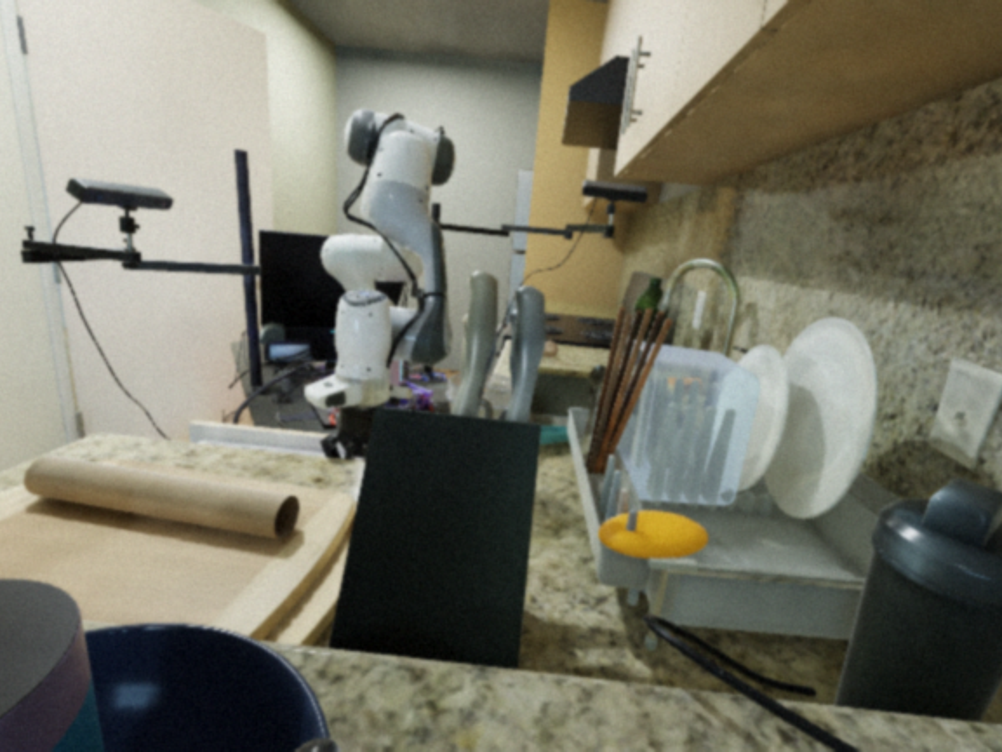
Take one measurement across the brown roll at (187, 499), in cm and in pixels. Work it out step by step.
Physical span: about 28.5 cm
Edge pixels: (26, 472), (297, 519)
Span in the image = sqrt((297 - 26)^2 + (519 - 472)^2) = 275 px
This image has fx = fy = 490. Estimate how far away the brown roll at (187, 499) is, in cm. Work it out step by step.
Depth = focal length * physical span / span in the image = 490 * 28.5 / 275 = 50.8 cm
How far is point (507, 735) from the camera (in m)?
0.244
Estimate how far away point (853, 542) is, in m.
0.591
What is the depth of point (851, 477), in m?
0.524
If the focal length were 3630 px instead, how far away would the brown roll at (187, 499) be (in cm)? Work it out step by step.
Depth = focal length * physical span / span in the image = 3630 * 28.5 / 275 = 376.2 cm
